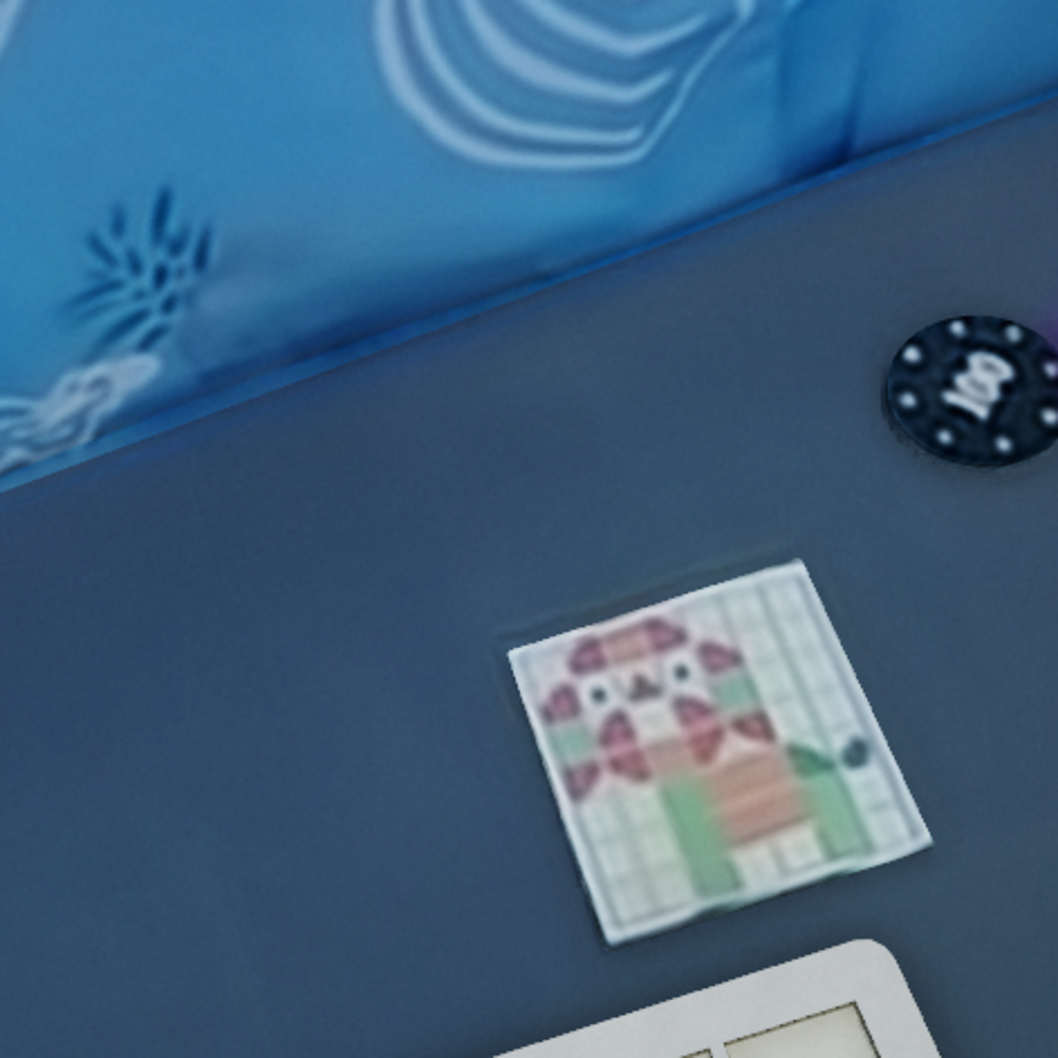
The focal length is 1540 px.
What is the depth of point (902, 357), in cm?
34.9
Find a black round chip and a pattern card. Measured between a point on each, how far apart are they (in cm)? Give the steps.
Black round chip: pixel (994, 418), depth ~ 33.9 cm
Pattern card: pixel (772, 731), depth ~ 31.8 cm
Gap across the image ~ 8.7 cm
Depth gap = 33.9 - 31.8 = 2.1 cm
Distance = sqrt(gap across the image**2 + depth gap**2) = sqrt(8.7**2 + 2.1**2) = 8.9 cm
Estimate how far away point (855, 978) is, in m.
0.29
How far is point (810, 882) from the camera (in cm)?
30.4
